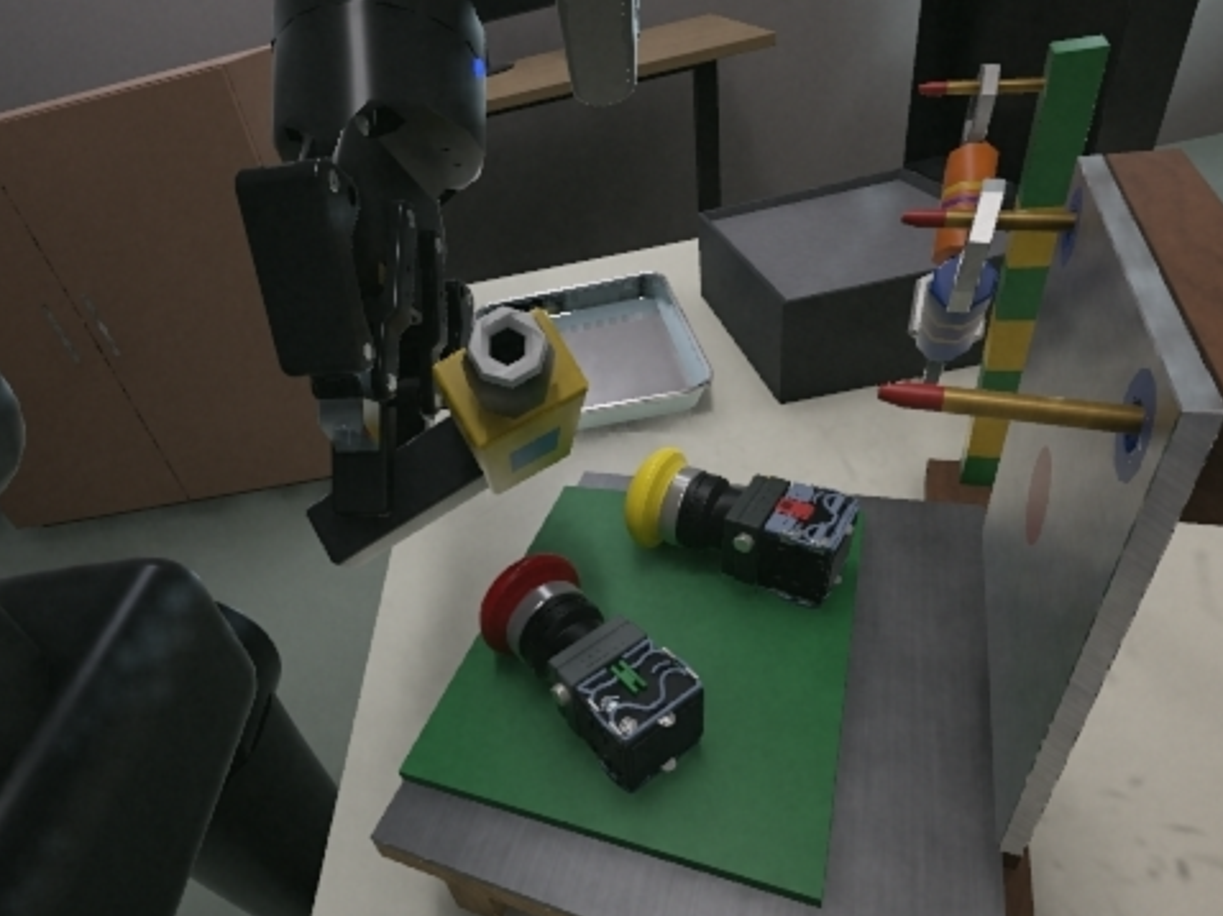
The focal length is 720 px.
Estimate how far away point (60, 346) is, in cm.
165.7
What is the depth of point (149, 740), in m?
0.334
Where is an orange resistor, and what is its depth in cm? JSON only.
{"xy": [981, 159], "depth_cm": 26.8}
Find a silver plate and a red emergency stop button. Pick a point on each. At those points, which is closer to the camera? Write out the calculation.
Silver plate: pixel (1057, 510), depth ≈ 15.4 cm
Red emergency stop button: pixel (635, 735), depth ≈ 19.5 cm
Comparison: 15.4 < 19.5
Closer to the camera: silver plate
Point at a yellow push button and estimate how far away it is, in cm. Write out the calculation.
Pixel: (684, 500)
Edges: (627, 498), (846, 555)
Span in the image = sqrt((846 - 627)^2 + (555 - 498)^2) = 226 px
Actual span ≈ 7.9 cm
Distance = focal length * actual span / span in the image = 720 * 7.9 / 226 = 25.2 cm
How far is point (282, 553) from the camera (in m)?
1.727
